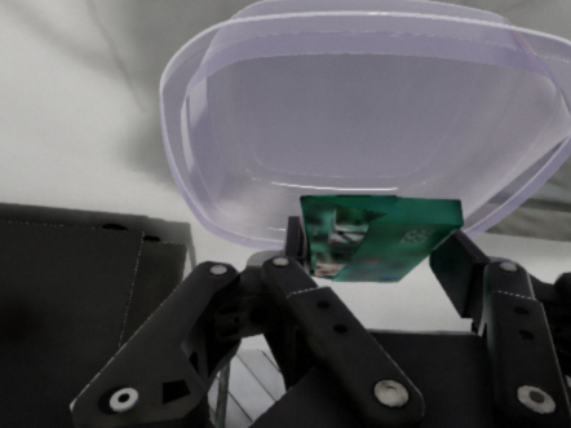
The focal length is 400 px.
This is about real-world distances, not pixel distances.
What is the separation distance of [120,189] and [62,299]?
0.274ft

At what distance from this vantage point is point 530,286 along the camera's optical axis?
11.0cm

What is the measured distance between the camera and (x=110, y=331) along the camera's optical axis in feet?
0.873

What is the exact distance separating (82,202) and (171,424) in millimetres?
278

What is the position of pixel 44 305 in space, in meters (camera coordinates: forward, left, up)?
(0.268, 0.160, -0.061)

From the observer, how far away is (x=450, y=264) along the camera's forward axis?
0.146 meters

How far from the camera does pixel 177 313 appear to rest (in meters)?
0.097

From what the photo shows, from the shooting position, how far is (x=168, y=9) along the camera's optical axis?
162 millimetres

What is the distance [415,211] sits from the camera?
138mm

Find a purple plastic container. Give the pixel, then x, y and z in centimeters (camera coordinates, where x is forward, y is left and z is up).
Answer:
(513,126), at (18.5, -10.7, 4.1)

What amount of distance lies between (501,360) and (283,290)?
0.171 ft

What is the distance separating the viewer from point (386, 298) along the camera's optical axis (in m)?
0.502

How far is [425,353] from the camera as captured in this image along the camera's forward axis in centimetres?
8.9

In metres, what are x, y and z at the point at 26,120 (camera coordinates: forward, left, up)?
(0.226, 0.145, 0.052)
